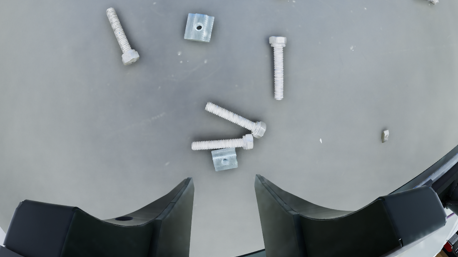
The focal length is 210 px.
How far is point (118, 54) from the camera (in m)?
0.139
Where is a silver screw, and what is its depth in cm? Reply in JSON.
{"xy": [248, 138], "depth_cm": 16.3}
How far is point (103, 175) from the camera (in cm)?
17.9
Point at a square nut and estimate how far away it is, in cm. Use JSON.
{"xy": [192, 25], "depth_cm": 13.0}
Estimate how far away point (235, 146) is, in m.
0.167
